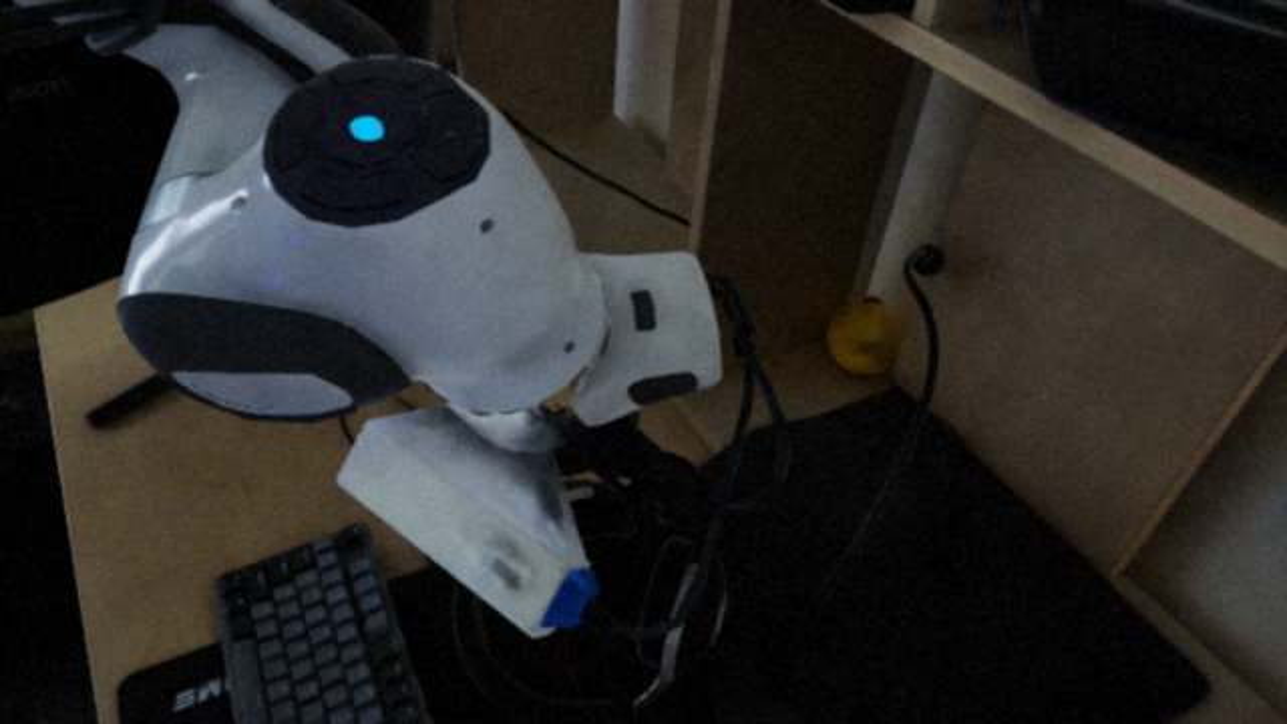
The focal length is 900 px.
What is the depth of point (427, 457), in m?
0.425
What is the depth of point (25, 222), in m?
0.784
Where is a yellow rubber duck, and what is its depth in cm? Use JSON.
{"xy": [871, 352], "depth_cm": 99.6}
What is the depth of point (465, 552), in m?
0.407
